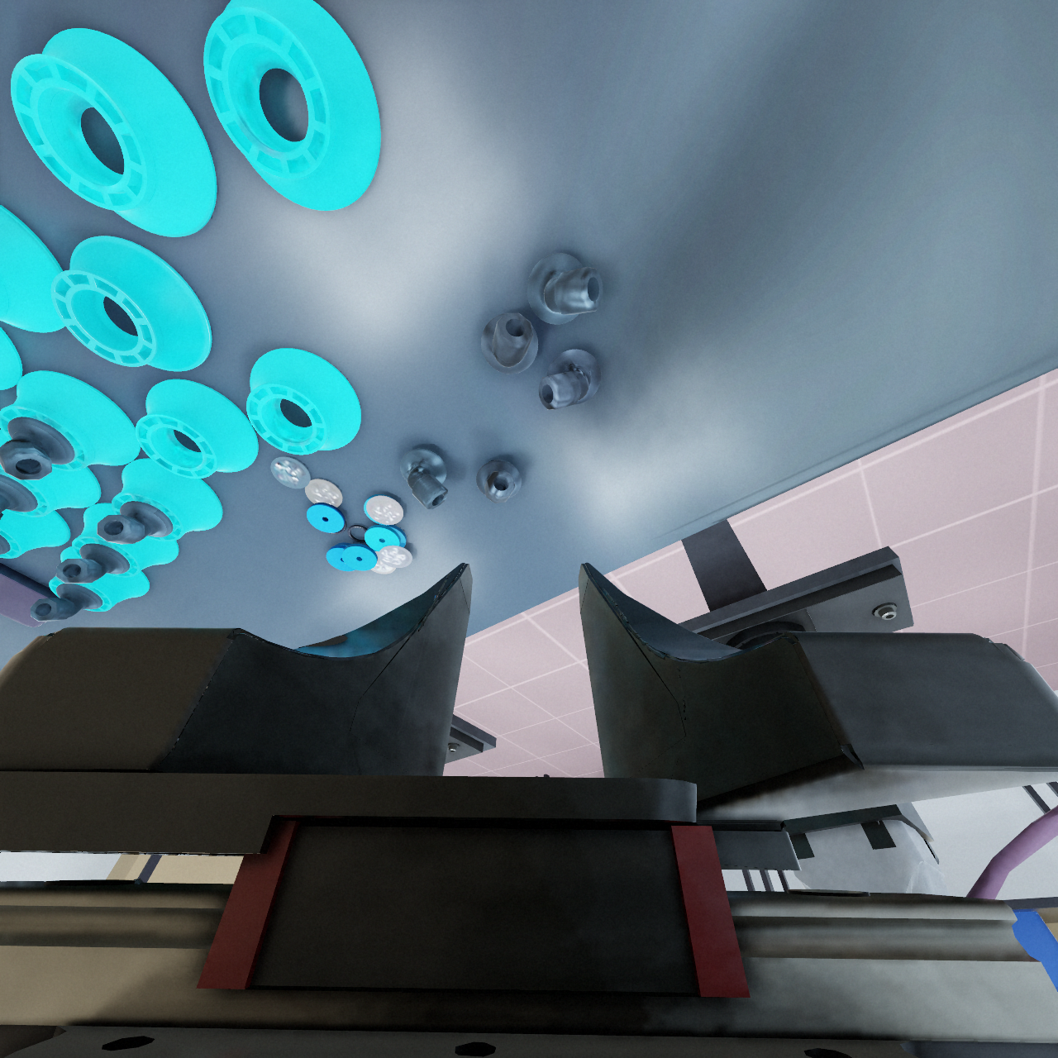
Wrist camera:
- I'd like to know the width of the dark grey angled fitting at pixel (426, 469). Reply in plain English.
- Looks like 27 millimetres.
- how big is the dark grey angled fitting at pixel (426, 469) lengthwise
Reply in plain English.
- close to 39 millimetres
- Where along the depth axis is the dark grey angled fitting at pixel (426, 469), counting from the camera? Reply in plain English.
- Somewhere near 251 millimetres.
